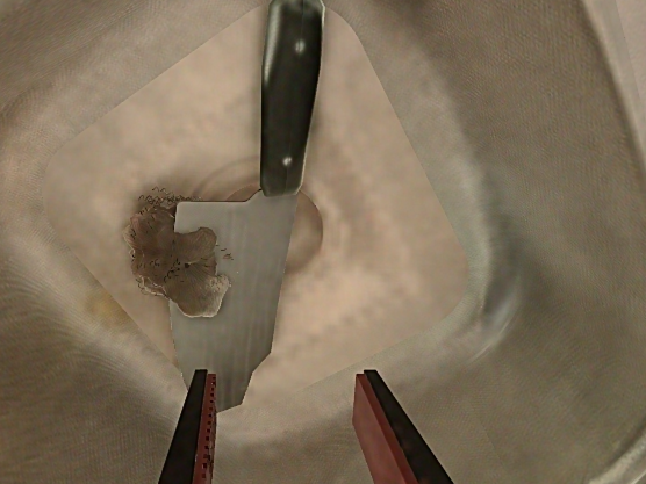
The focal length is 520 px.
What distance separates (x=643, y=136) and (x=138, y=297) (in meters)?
0.30

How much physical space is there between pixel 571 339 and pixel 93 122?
324 mm

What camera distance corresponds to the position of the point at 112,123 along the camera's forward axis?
0.31 m

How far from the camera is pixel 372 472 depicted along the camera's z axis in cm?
16.1

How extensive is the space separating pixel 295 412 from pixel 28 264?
237mm

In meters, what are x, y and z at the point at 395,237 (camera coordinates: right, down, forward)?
(0.044, 0.000, 0.373)

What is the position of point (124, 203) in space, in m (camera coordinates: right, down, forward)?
(-0.137, -0.024, 0.332)

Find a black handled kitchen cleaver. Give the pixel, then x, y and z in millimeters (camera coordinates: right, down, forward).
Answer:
(237, 222), at (-60, -10, 335)

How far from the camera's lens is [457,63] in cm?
30.5

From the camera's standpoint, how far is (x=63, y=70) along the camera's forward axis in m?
0.27

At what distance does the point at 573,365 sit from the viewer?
342mm

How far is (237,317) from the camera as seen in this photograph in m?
0.37

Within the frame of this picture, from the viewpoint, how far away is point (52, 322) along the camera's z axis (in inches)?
12.83

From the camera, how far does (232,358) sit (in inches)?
15.12
